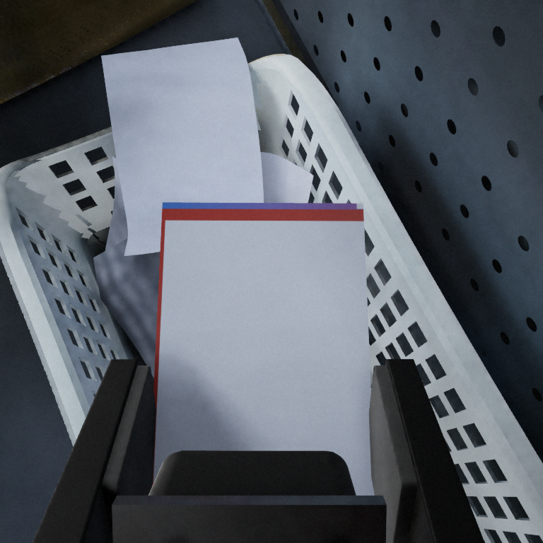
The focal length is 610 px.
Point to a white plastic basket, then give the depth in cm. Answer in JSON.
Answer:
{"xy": [524, 479], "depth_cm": 17.7}

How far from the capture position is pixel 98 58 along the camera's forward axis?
0.322 m

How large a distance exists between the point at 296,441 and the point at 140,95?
148 mm

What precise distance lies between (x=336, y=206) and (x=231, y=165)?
0.268 ft

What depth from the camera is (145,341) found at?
0.263 m

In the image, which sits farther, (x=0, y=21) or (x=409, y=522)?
(x=0, y=21)

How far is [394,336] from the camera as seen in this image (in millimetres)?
224

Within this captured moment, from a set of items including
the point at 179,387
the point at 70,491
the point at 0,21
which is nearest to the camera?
the point at 70,491

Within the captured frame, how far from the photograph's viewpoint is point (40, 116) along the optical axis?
31.1 cm

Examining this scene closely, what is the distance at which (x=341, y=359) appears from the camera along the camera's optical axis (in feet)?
0.513

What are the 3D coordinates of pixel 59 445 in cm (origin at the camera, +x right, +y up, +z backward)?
(-9.2, -7.5, -26.2)

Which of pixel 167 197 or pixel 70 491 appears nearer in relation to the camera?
pixel 70 491

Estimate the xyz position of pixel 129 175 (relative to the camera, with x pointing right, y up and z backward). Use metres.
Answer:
(-0.055, 0.037, -0.234)

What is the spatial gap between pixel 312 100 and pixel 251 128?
0.094ft

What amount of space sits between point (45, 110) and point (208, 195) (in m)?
0.127

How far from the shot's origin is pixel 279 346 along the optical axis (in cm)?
15.7

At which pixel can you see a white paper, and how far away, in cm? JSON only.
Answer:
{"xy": [187, 119], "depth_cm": 23.4}

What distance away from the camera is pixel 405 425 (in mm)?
127

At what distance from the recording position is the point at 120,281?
0.263 m
